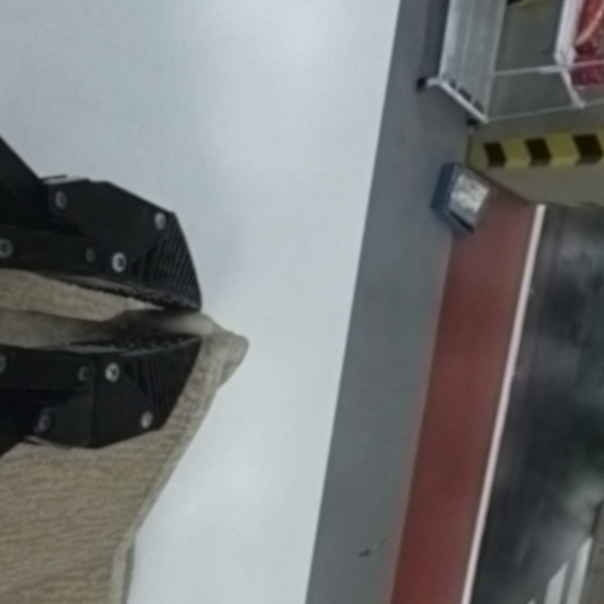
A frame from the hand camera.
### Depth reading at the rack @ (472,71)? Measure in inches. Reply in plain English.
Along the camera's viewing axis, the rack @ (472,71) is 71.7in out.

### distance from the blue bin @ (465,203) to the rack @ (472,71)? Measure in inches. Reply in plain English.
The Euclidean distance from the blue bin @ (465,203) to the rack @ (472,71) measures 19.5in.

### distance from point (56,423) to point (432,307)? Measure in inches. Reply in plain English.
The straight-line distance between point (56,423) and point (432,307) is 78.4in.

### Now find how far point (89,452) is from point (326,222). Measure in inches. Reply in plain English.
The distance from point (326,222) to point (89,452) is 10.9in.

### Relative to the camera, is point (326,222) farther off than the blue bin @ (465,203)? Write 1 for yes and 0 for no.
0

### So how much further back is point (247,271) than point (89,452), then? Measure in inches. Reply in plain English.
Measured from the camera, point (247,271) sits behind point (89,452) by 6.5in.

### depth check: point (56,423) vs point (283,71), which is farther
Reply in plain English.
Measured from the camera, the farther of point (56,423) and point (283,71) is point (283,71).

